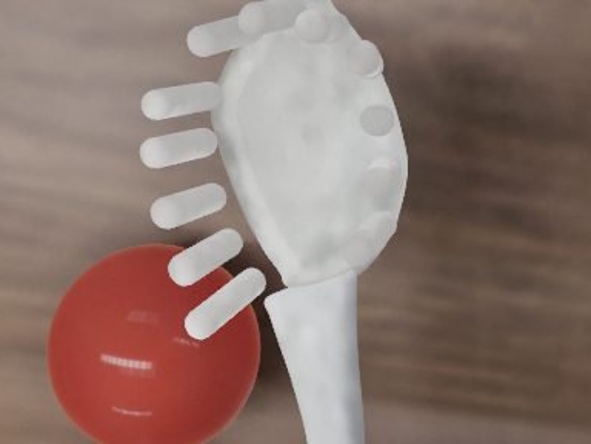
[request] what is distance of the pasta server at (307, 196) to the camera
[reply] 139 mm
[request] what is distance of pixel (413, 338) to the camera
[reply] 198 mm
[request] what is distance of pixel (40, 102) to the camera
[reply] 199 mm
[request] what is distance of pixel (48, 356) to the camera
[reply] 171 mm
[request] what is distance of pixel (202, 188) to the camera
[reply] 131 mm
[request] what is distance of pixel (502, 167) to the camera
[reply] 190 mm
